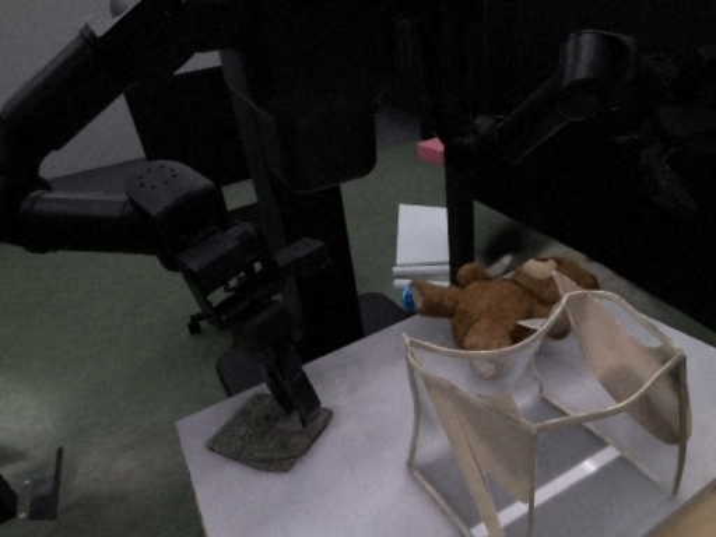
Question: how much behind the surface at x=697, y=392 is the surface at x=650, y=266
Report lengths in cm.
Answer: 88.0 centimeters

Question: Tell me how far into the scene the surface at x=463, y=396 sits, measured from the camera. Report lengths in cm.
Answer: 49.3 centimeters

Question: Now determine: the surface at x=31, y=132 or the surface at x=704, y=288, which is farther from the camera?
Answer: the surface at x=704, y=288

Question: Camera-to-surface at x=326, y=242 range in cm?
Answer: 110.9 centimeters

Question: From the camera, how far is the clear tote bag at x=618, y=389 in cm?
Answer: 60.7 centimeters

Question: Checking: how far is the surface at x=98, y=368 from my camera right now in cm?
Answer: 199.5 centimeters

Question: Distance between the surface at x=650, y=266 and the clear tote bag at x=618, y=389 please
Report lengths in cm.
Answer: 118.8 centimeters

